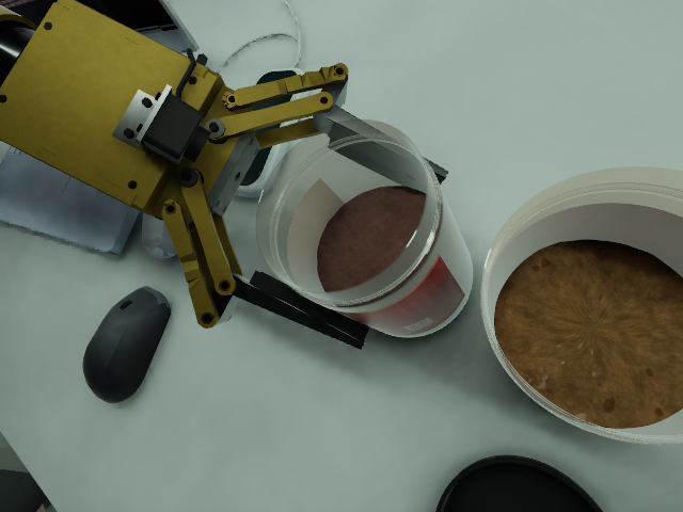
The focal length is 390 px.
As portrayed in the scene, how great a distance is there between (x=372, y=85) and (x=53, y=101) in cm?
23.2

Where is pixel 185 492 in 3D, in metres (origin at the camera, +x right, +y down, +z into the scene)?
(-0.116, 0.176, 0.287)

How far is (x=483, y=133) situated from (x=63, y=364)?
44.9 centimetres

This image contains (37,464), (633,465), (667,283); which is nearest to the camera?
(667,283)

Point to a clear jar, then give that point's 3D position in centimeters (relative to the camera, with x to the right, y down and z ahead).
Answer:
(338, 220), at (-0.2, -2.1, 23.1)

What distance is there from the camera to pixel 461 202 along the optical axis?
26.6 centimetres

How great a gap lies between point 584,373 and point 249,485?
22.4 cm

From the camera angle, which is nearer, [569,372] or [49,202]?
[569,372]

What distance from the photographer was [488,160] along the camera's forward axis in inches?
10.52

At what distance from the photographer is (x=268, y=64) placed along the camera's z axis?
1.327 ft

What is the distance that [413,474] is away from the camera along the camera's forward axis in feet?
0.741

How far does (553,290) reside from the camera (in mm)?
179

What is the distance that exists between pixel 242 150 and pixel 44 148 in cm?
9.7

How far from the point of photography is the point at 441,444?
0.225m

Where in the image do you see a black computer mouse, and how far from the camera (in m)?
(109, 354), 0.317 m

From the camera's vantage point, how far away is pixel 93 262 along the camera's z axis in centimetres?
42.6

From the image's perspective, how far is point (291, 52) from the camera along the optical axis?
0.394 m

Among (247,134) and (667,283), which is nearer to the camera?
(667,283)

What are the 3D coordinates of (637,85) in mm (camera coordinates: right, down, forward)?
(185, -106, 241)
